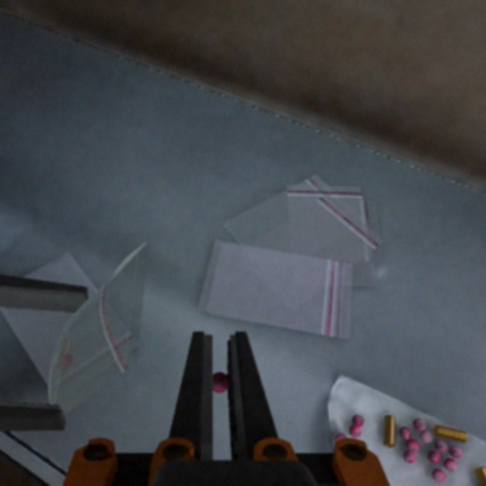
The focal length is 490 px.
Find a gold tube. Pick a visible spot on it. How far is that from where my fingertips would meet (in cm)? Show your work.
Where the fingertips would meet: pixel (219, 360), depth ≈ 19.0 cm
Gold tube: pixel (457, 436), depth ≈ 31.9 cm
Ahead = object depth − fingertip depth = 31.9 − 19.0 = 12.9 cm
Right of the fingertips ≈ 15.5 cm
Down from the fingertips ≈ 7.9 cm
Distance = √(ahead² + right² + down²) = √(12.9² + 15.5² + 7.9²) = 21.7 cm
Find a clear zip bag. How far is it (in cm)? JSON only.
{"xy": [115, 325], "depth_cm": 22.4}
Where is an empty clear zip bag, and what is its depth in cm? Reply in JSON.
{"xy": [347, 284], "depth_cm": 39.1}
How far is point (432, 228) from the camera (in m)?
0.43
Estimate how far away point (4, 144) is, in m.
0.49
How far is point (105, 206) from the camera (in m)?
0.45
